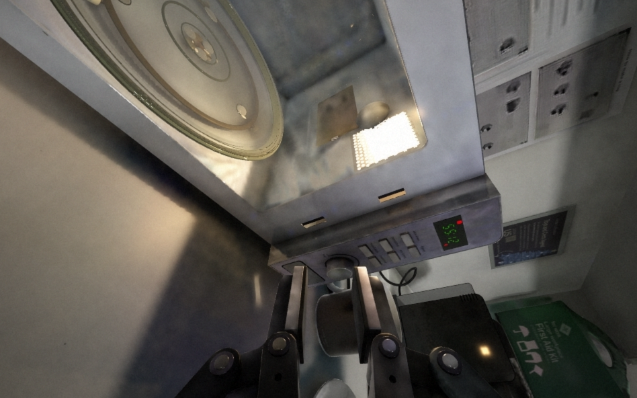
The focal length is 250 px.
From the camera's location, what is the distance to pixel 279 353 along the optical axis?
0.084 m

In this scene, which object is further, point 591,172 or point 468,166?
point 591,172

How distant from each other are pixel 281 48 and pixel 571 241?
1078mm

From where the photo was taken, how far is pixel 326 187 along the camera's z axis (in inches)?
9.21

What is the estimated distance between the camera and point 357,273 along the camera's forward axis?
0.122 metres

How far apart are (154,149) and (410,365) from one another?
0.226m

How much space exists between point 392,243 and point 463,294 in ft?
1.916

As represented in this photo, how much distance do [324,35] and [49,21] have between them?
0.324 meters

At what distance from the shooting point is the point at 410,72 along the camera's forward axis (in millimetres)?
157

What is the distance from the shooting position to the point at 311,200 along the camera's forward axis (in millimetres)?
247

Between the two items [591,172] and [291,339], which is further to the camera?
[591,172]

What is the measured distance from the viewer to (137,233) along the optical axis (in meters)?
0.192

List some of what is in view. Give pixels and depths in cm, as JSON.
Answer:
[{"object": "glass microwave turntable", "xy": [199, 35], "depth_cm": 26.1}]

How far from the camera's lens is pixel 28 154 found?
152mm

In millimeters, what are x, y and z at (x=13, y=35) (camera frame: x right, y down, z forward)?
(-178, -95, 146)

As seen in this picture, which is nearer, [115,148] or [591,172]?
[115,148]

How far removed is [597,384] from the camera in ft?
2.826

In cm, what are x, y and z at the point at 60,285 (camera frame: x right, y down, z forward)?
(-14.9, 5.0, 14.6)
